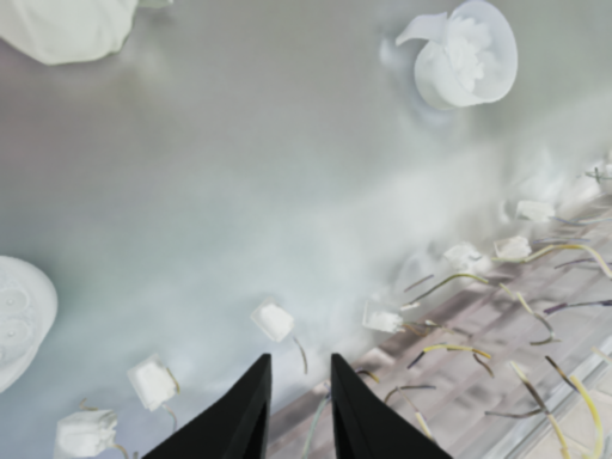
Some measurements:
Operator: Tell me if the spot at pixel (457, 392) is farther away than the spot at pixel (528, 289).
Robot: nope
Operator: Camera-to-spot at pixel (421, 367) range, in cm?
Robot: 26.5cm
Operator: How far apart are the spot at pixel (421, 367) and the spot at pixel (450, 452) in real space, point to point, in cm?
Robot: 7.4cm
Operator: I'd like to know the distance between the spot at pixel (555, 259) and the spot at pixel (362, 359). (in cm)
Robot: 26.3cm
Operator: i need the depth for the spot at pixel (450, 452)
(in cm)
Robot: 19.5cm
